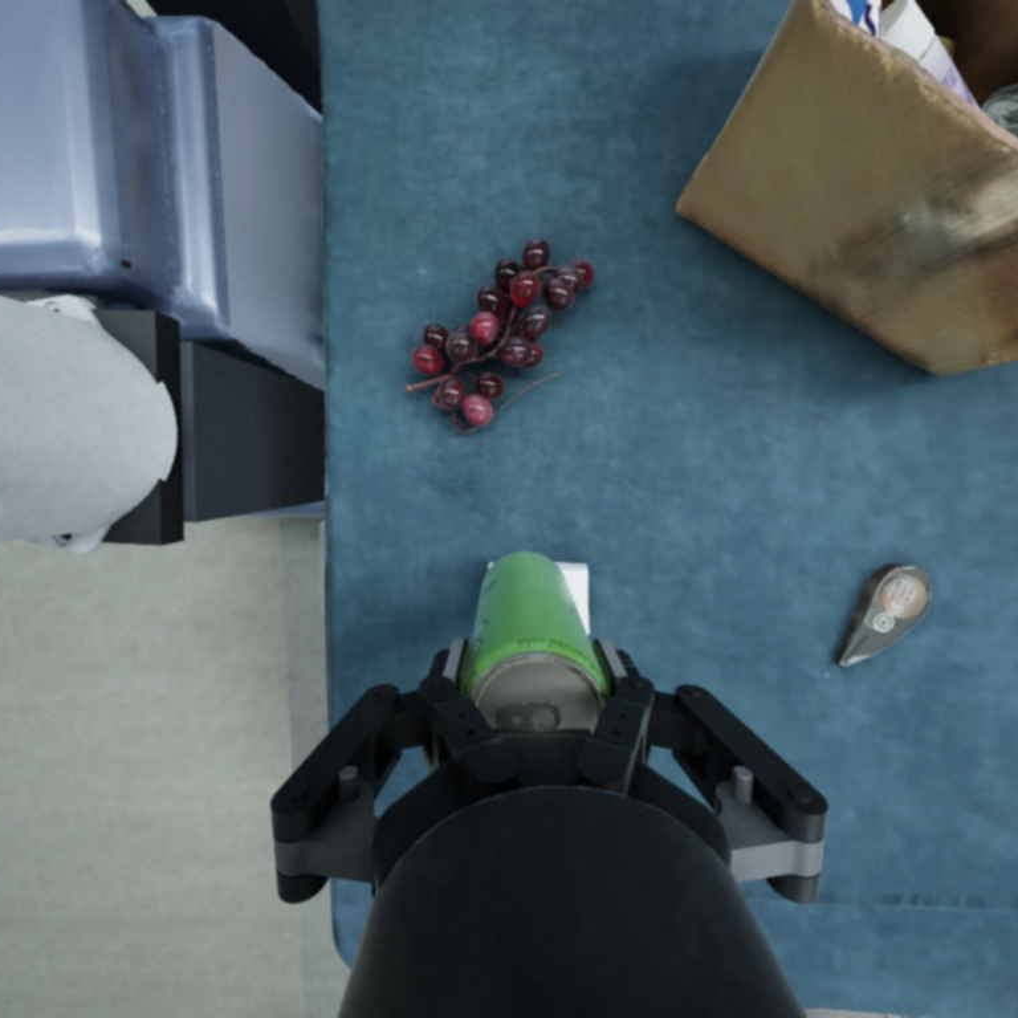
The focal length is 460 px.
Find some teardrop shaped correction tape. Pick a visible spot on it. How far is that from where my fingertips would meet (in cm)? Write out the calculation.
Where the fingertips would meet: pixel (531, 662), depth ~ 20.9 cm
Teardrop shaped correction tape: pixel (896, 610), depth ~ 33.8 cm
Ahead = object depth - fingertip depth = 33.8 - 20.9 = 12.9 cm
Right of the fingertips ~ 27.5 cm
Down from the fingertips ~ 0.5 cm
Total distance = sqrt(ahead**2 + right**2 + down**2) = sqrt(12.9**2 + 27.5**2 + 0.5**2) = 30.4 cm
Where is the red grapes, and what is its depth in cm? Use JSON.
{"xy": [525, 292], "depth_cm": 29.1}
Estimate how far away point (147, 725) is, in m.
1.199
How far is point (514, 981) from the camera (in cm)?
5.3
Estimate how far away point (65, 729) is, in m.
1.208
